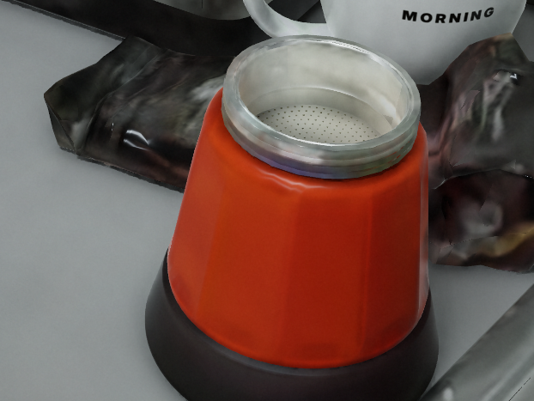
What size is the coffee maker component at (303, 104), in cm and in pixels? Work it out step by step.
Actual size ≈ 6.9 cm
Edge pixels: (222, 94), (419, 119)
Apparent size = √((419 - 222)² + (119 - 94)²) = 199 px
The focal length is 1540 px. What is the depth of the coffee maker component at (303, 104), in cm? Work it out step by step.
Distance = focal length · actual size / apparent size = 1540 · 6.9 / 199 = 53.4 cm
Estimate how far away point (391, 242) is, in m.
0.544
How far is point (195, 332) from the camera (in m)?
0.572
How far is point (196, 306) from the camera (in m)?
0.568
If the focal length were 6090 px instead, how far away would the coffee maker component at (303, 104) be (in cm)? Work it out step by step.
Distance = focal length · actual size / apparent size = 6090 · 6.9 / 199 = 211.2 cm
